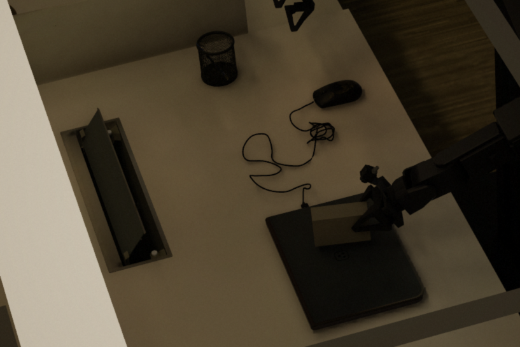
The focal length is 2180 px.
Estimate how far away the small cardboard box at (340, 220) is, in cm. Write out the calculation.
Real size ≈ 8.3 cm
Edges: (338, 204), (343, 243)
Apparent size = √((343 - 338)² + (243 - 204)²) = 39 px
Depth = focal length · real size / apparent size = 2180 · 8.3 / 39 = 463.9 cm
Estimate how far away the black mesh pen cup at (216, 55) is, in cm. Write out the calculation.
Real size ≈ 12.7 cm
Edges: (213, 31), (221, 86)
Apparent size = √((221 - 213)² + (86 - 31)²) = 56 px
Depth = focal length · real size / apparent size = 2180 · 12.7 / 56 = 494.4 cm
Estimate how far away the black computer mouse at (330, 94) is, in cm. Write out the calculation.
Real size ≈ 11.2 cm
Edges: (313, 98), (361, 88)
Apparent size = √((361 - 313)² + (98 - 88)²) = 49 px
Depth = focal length · real size / apparent size = 2180 · 11.2 / 49 = 498.3 cm
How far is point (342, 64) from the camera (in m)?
5.033
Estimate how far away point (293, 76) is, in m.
5.014
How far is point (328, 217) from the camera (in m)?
4.453
